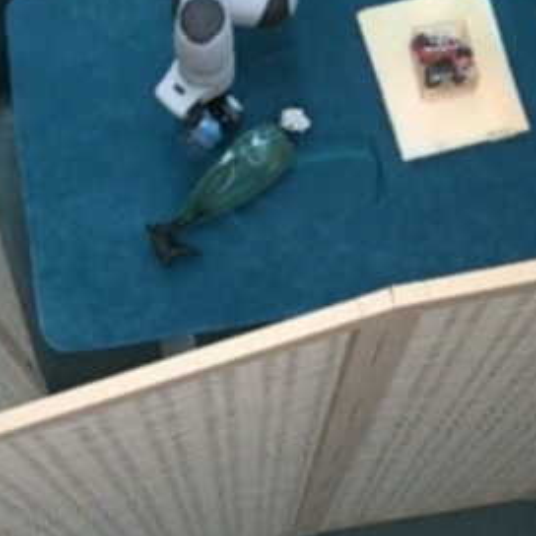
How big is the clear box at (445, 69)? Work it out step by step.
Physical size ≈ 13.1 cm
Opposite edges: (435, 21), (452, 98)
Size in pixels = √((452 - 435)² + (98 - 21)²) = 79 px
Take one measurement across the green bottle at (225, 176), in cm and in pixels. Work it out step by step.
Physical size ≈ 8.4 cm
Opposite edges: (212, 163), (248, 198)
Size in pixels = √((248 - 212)² + (198 - 163)²) = 50 px
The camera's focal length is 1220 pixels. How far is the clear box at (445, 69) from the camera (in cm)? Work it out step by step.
Distance = focal length · physical size / size in pixels = 1220 · 13.1 / 79 = 202.3 cm
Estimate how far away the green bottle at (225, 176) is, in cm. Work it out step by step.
Distance = focal length · physical size / size in pixels = 1220 · 8.4 / 50 = 205.0 cm
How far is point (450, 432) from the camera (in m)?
1.72
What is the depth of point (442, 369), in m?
1.33
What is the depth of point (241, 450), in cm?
150.6
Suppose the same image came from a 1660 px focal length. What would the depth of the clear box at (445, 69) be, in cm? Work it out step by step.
Distance = focal length · physical size / size in pixels = 1660 · 13.1 / 79 = 275.3 cm
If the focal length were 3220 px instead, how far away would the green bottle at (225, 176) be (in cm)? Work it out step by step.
Distance = focal length · physical size / size in pixels = 3220 · 8.4 / 50 = 541.0 cm
